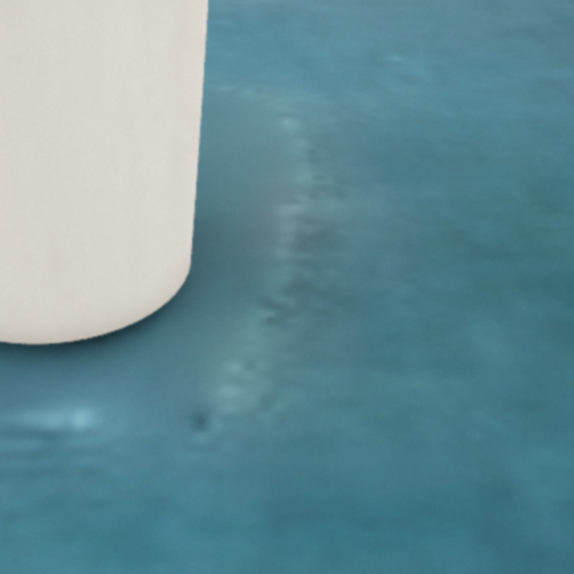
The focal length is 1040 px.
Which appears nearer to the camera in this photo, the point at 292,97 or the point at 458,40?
the point at 292,97

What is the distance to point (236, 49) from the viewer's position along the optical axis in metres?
0.308

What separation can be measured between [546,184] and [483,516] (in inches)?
4.17

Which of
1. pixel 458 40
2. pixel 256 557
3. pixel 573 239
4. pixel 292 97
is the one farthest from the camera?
pixel 458 40

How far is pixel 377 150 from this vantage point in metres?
0.254

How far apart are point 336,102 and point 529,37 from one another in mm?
78

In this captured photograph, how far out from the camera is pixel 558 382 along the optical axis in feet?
0.598

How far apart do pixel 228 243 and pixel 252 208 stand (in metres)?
0.015

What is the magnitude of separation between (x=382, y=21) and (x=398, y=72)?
4.1 cm

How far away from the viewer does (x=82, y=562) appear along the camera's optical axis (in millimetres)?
148

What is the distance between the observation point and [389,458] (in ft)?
0.546

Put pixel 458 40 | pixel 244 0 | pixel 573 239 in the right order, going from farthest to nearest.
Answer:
pixel 244 0 > pixel 458 40 > pixel 573 239

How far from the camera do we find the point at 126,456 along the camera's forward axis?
16.5 cm

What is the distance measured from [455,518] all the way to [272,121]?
0.138m

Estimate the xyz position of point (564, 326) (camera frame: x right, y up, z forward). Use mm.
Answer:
(51, -7, 196)

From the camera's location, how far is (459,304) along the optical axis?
201 mm

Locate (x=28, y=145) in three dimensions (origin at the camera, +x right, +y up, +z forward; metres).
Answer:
(-0.040, 0.022, 0.160)

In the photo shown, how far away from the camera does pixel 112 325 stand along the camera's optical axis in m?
0.190

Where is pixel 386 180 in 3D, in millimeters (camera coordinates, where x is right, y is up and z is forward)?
(23, 25, 241)

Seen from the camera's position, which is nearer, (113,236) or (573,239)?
(113,236)

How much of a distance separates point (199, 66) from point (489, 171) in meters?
0.092

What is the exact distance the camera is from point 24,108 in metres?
0.156

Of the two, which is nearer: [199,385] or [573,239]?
[199,385]
